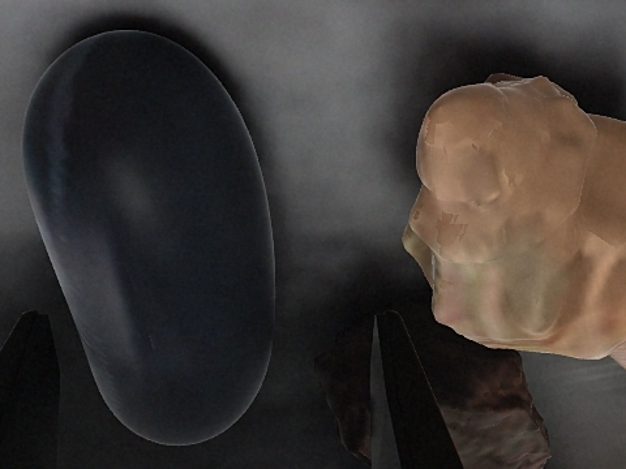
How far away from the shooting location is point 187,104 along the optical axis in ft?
0.284

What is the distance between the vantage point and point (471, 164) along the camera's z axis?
0.079 m

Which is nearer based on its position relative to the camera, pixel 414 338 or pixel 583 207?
pixel 583 207

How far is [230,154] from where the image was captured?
0.297 ft

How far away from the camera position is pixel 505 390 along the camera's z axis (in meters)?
0.124

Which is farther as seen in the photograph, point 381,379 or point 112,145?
point 381,379

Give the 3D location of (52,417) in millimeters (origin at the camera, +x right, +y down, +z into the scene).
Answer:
(-33, 23, 112)

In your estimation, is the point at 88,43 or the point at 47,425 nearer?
the point at 88,43

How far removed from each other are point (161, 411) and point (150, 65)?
0.046 m

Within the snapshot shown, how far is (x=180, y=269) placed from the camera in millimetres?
90

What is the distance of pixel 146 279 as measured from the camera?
0.090m

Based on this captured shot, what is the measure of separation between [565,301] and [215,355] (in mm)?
39

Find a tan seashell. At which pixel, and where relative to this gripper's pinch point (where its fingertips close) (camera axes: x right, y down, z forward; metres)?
[590, 274], offset (0.039, -0.010, -0.027)

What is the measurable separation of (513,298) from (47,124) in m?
0.047

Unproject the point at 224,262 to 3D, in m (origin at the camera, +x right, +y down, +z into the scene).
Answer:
(-0.009, 0.003, 0.093)

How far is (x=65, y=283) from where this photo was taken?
0.096 metres

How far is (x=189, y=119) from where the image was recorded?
0.086 m
